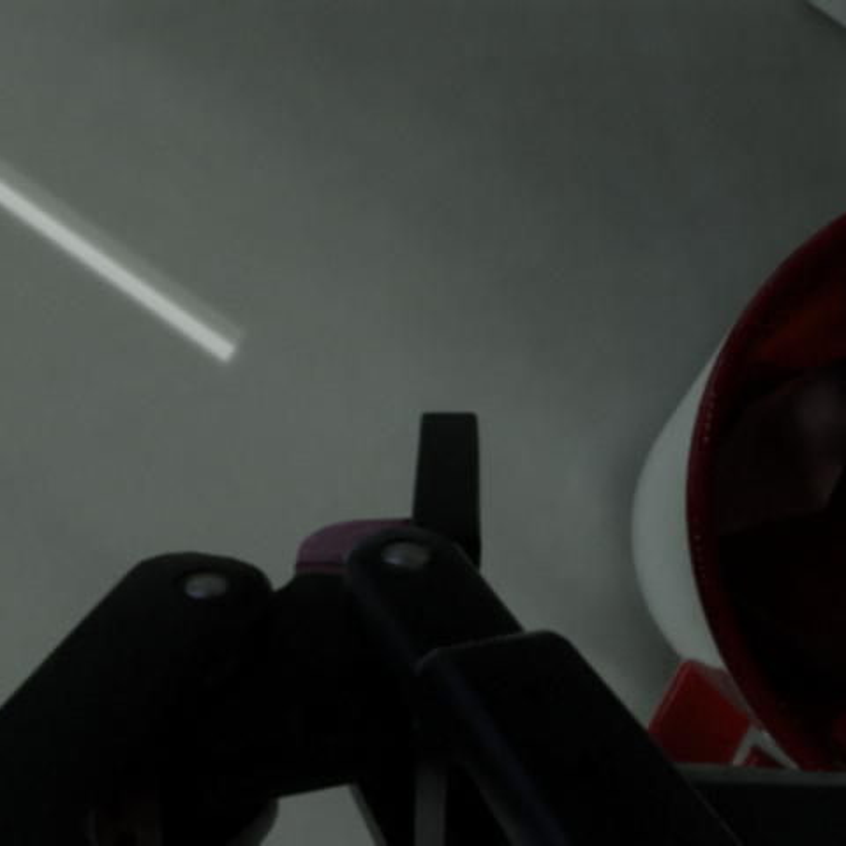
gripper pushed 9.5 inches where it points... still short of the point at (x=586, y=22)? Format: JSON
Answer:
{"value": false}
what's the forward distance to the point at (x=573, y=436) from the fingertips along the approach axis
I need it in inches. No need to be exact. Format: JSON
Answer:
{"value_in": 4}
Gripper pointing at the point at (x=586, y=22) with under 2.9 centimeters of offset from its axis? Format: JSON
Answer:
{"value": false}
